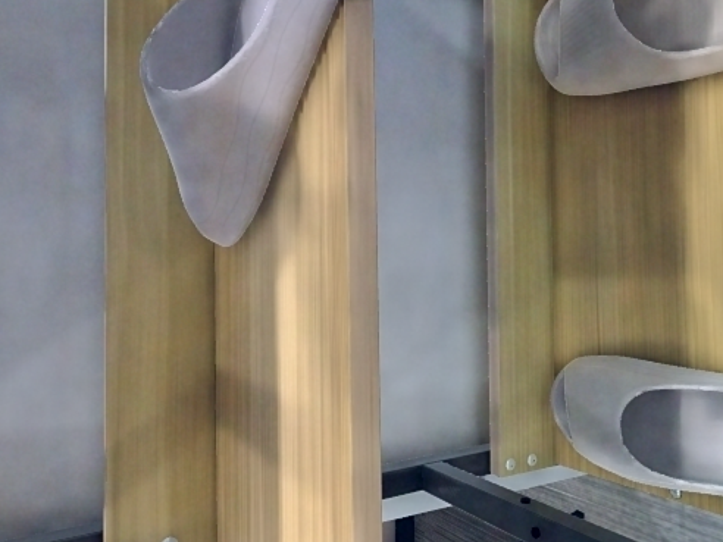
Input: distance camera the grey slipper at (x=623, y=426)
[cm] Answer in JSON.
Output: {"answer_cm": 54.3}
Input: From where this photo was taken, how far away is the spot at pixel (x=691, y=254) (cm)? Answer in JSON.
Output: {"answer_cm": 50.4}
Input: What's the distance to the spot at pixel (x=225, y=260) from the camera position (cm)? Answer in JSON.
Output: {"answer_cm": 43.4}
